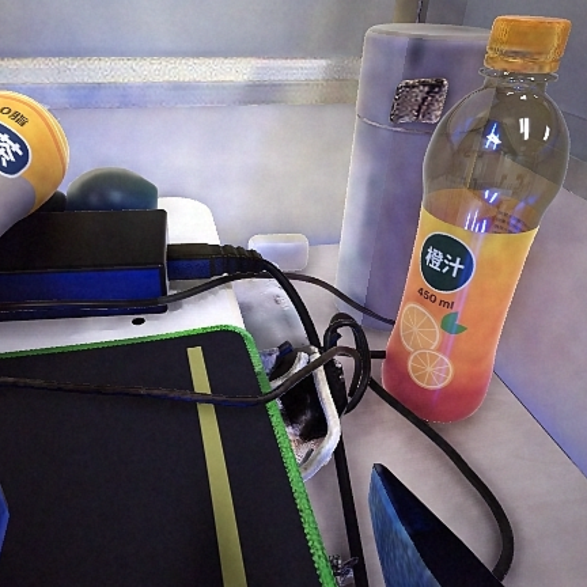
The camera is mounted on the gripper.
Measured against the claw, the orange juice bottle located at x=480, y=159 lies right.
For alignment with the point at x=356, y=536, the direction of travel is right.
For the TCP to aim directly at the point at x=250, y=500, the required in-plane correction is 1 centimeter to the right and 7 centimeters down.
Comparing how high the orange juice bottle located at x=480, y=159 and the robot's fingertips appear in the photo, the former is higher.
